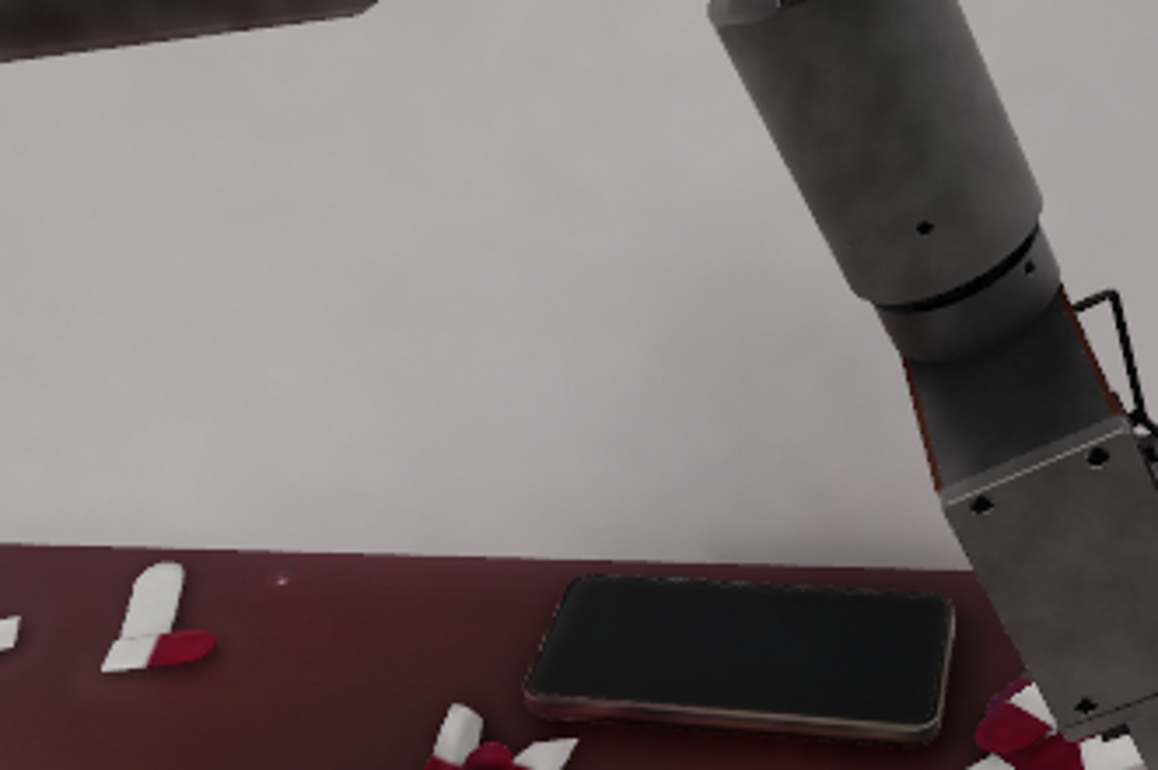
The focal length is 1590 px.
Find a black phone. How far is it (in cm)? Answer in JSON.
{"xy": [732, 673], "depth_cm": 63.7}
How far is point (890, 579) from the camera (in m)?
0.691
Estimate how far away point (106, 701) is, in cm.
69.6
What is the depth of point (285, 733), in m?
0.664
